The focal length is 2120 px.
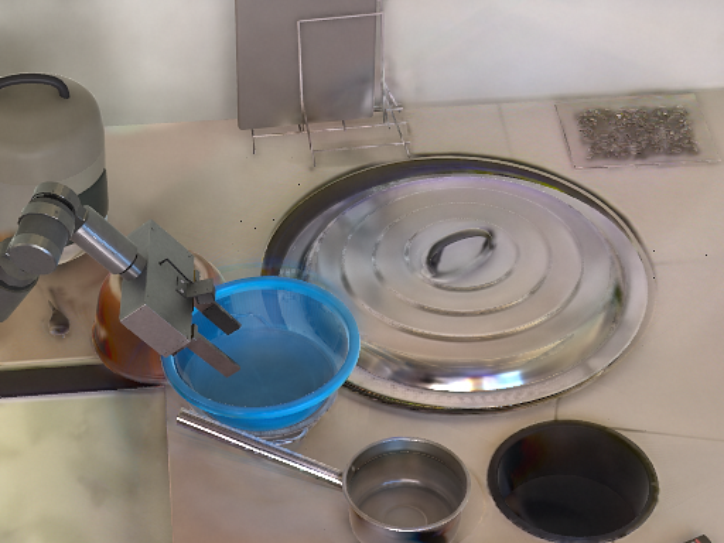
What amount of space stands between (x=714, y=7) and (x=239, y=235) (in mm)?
905

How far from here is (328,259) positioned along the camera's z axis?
3279 millimetres

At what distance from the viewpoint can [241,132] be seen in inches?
141.10

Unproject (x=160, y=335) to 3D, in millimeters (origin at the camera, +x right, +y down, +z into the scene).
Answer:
(-248, 79, 2613)

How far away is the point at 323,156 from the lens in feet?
11.609

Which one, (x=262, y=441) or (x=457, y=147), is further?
(x=457, y=147)

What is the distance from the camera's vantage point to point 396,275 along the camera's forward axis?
10.573 ft

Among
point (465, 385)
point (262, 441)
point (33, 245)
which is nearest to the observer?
point (33, 245)

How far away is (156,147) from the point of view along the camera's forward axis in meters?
3.547

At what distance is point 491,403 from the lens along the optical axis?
10.091 ft

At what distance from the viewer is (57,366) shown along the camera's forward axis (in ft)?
10.355

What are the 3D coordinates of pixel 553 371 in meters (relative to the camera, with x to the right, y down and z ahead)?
(0.282, 0.147, 3.118)

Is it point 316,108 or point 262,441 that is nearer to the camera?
point 262,441

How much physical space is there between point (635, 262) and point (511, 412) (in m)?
0.384

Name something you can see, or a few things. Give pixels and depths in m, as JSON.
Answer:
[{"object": "large round cookware", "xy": [355, 185], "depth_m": 3.482}, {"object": "round black container", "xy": [574, 461], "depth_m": 3.110}, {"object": "large steel wok lid", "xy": [453, 273], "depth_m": 3.214}, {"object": "steel saucepan", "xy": [375, 482], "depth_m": 2.898}]

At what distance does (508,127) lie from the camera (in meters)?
3.608

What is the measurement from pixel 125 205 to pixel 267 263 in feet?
0.909

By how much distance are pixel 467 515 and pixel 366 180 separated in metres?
0.754
